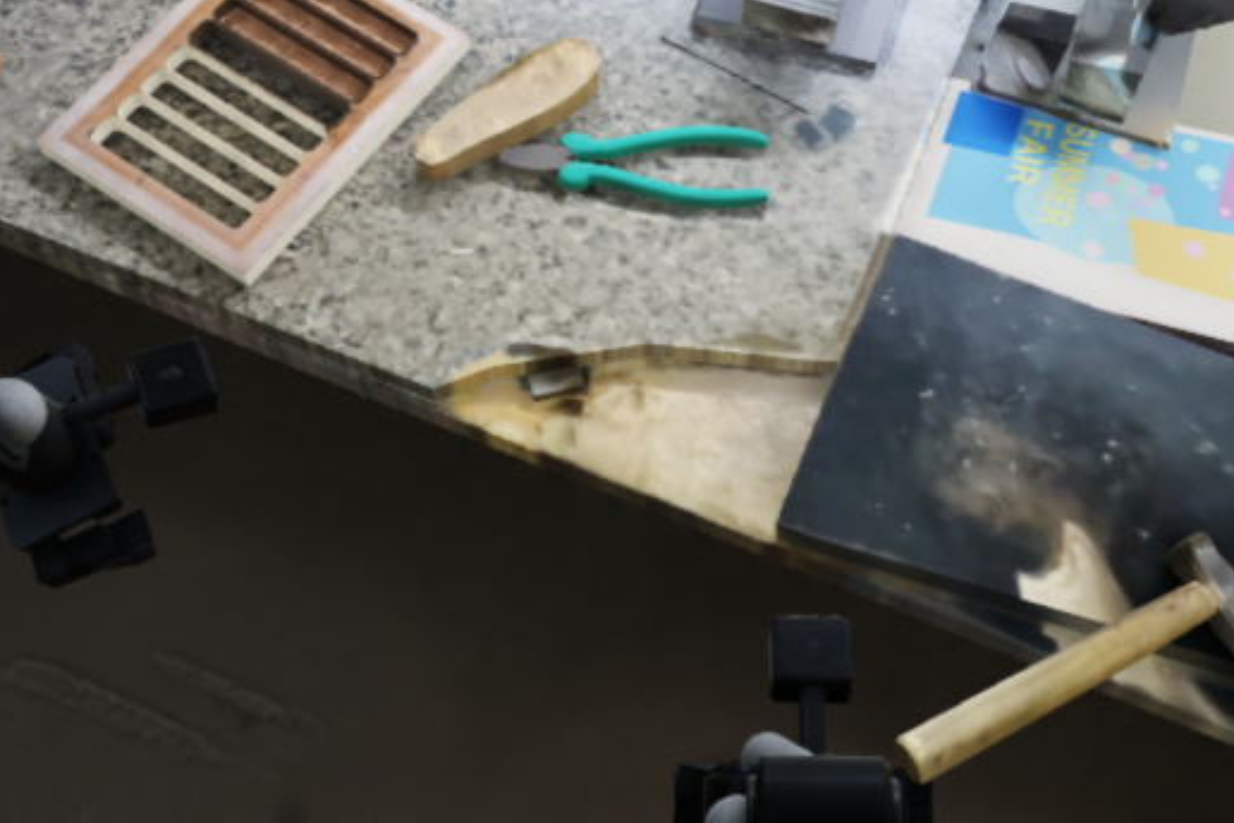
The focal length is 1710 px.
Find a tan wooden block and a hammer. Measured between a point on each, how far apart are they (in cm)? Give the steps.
Tan wooden block: at (489, 130), depth ≈ 113.0 cm
Hammer: at (1232, 608), depth ≈ 98.8 cm
Gap in the image plane ≈ 53.9 cm
Depth gap = 113.0 - 98.8 = 14.2 cm
Total distance = √(gap in the image plane² + depth gap²) = √(53.9² + 14.2²) = 55.7 cm
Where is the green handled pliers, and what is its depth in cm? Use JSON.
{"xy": [575, 151], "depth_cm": 113.9}
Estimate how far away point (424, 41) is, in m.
1.170
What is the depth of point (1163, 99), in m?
1.199
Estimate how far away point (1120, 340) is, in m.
1.093
